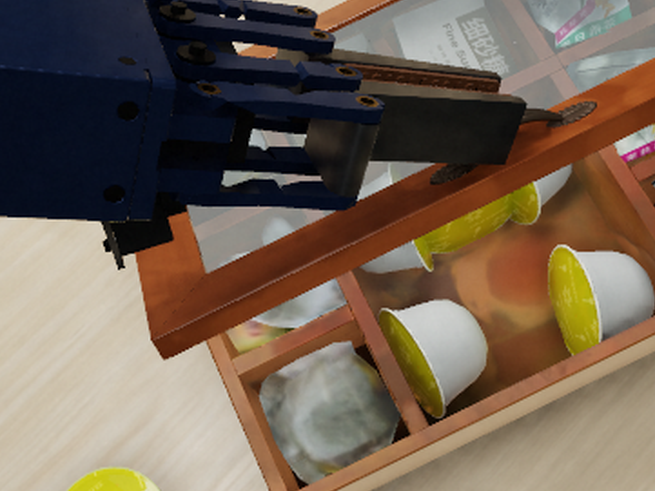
whats closer to the camera the point at (x=289, y=325) or the point at (x=590, y=95)
a) the point at (x=590, y=95)
b) the point at (x=289, y=325)
-> a) the point at (x=590, y=95)
Of the point at (x=410, y=245) and the point at (x=269, y=263), which has the smaller depth?
a) the point at (x=269, y=263)
b) the point at (x=410, y=245)
-> a) the point at (x=269, y=263)
How far apart, point to point, are the point at (x=289, y=325) and the point at (x=269, y=263)?
a) 7.8 centimeters
b) 13.1 centimeters
c) 4.7 centimeters
-> b) 13.1 centimeters
Taking depth into account, what's the distance between the point at (x=169, y=261) and the point at (x=635, y=374)?
a) 23.3 centimeters
b) 8.1 centimeters
c) 39.6 centimeters
d) 13.7 centimeters
-> a) 23.3 centimeters
Could you check which is nearer to the camera, the point at (x=309, y=433) or the point at (x=169, y=261)?
a) the point at (x=309, y=433)
b) the point at (x=169, y=261)
-> b) the point at (x=169, y=261)
what depth is the point at (x=635, y=374) at
a) 47.0 centimeters
b) 80.0 centimeters
c) 231.7 centimeters
d) 136.1 centimeters
-> a) 47.0 centimeters
